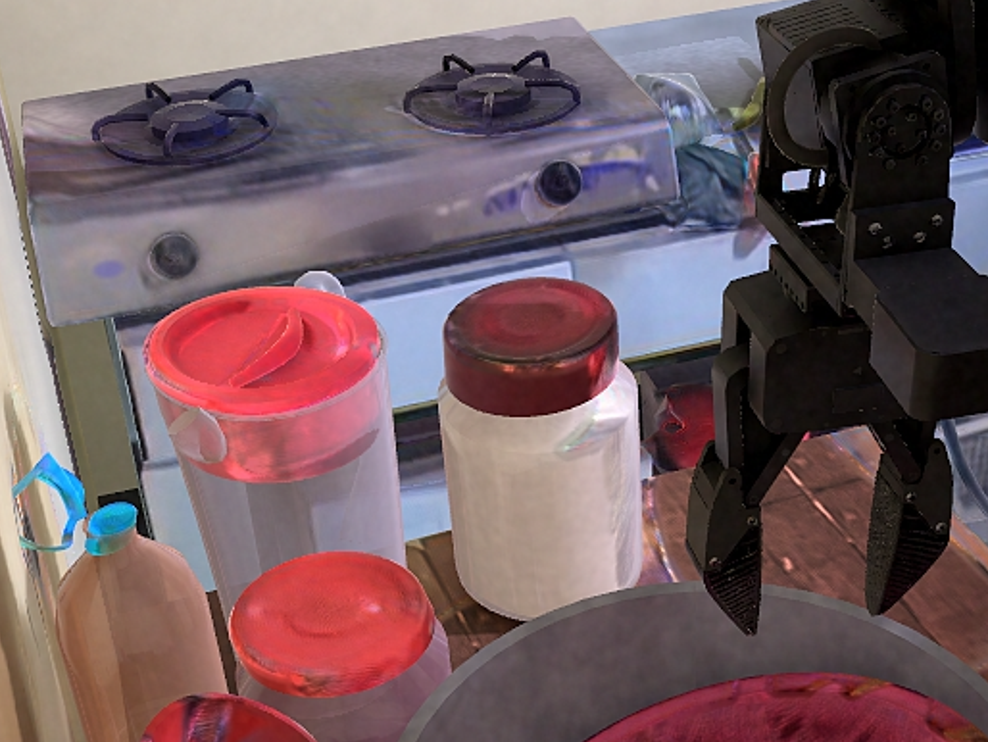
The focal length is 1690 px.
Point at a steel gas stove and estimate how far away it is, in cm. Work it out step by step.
Location: (368, 187)
Endpoints: (29, 216), (662, 110)
Size in pixels = sqrt((662 - 29)^2 + (216 - 110)^2) = 642 px
Actual size ≈ 69.4 cm
Depth = focal length * actual size / size in pixels = 1690 * 69.4 / 642 = 182.7 cm
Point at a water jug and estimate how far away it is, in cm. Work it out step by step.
Location: (323, 469)
Endpoints: (190, 500), (393, 436)
Size in pixels = sqrt((393 - 190)^2 + (500 - 436)^2) = 213 px
Actual size ≈ 12.0 cm
Depth = focal length * actual size / size in pixels = 1690 * 12.0 / 213 = 95.2 cm
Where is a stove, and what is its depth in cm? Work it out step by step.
Location: (245, 120)
Endpoints: (92, 127), (276, 119)
Size in pixels = sqrt((276 - 92)^2 + (127 - 119)^2) = 184 px
Actual size ≈ 20.5 cm
Depth = focal length * actual size / size in pixels = 1690 * 20.5 / 184 = 188.3 cm
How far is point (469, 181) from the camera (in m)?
1.838
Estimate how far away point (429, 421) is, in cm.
221.4
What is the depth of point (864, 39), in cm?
61.5
